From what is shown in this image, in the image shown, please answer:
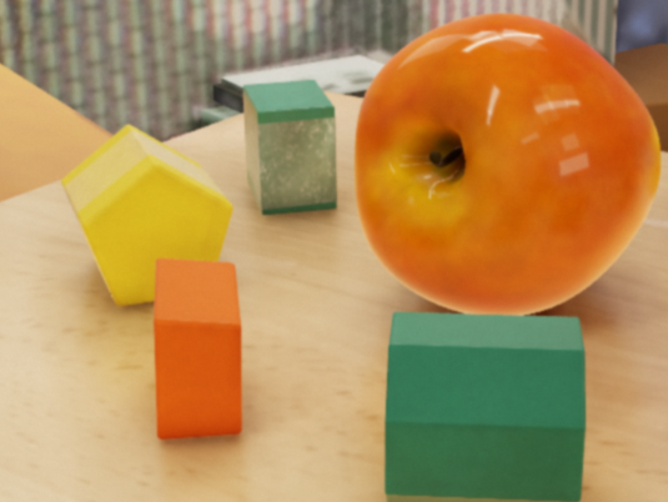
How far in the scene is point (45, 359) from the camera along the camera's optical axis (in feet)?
1.16

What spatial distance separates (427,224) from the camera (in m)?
0.34

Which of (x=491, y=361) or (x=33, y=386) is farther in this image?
(x=33, y=386)

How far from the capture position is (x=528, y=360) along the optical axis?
26.8 centimetres

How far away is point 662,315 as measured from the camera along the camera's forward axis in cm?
37.4

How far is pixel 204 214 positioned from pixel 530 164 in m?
0.09

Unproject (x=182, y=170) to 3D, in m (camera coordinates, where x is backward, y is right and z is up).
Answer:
(-0.386, -0.041, 0.022)

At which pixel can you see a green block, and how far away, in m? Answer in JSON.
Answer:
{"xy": [497, 410], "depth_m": 0.265}

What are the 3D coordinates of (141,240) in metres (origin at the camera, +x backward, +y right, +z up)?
(-0.376, -0.050, 0.003)

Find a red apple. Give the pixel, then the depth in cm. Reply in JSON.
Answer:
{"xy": [531, 124], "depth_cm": 33.1}

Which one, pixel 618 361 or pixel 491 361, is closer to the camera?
pixel 491 361

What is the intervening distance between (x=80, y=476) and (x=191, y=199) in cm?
9.8

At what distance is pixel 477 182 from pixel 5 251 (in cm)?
15.7

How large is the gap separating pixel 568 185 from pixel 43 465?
0.13 metres

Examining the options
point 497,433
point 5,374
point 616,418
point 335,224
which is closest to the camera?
point 497,433

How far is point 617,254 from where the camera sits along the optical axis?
0.36m

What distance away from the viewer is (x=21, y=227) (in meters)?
0.44

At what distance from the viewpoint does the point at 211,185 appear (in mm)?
392

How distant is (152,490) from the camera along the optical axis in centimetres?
29.6
